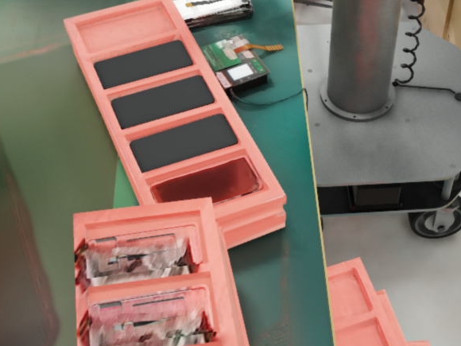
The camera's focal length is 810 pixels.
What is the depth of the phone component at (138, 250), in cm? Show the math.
Physical size ≈ 15.2 cm
Endpoints: (86, 257), (201, 242)
Apparent size = √((201 − 86)² + (257 − 242)²) = 116 px
Distance = focal length × physical size ÷ apparent size = 810 × 15.2 ÷ 116 = 106.1 cm
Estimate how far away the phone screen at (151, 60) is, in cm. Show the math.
Physical size ≈ 16.6 cm
Endpoints: (97, 76), (187, 51)
Apparent size = √((187 − 97)² + (76 − 51)²) = 93 px
Distance = focal length × physical size ÷ apparent size = 810 × 16.6 ÷ 93 = 144.6 cm
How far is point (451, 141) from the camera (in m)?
1.99
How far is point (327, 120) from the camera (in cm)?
202.3
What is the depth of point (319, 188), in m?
2.02
